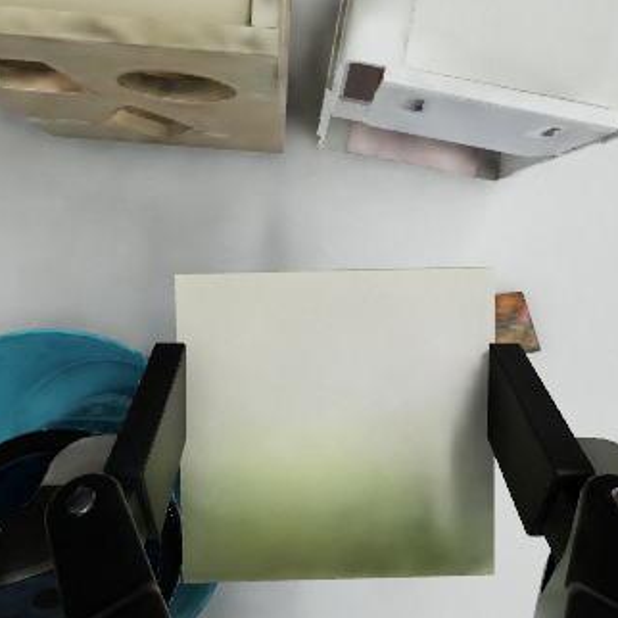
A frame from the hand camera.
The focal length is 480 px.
1. What distance separates the wooden shape sorter at 83,98 from the camera, in cm? A rough figure will do.
approximately 22 cm
2. Is the wooden shape sorter at 83,98 left or right of the robot hand?
left
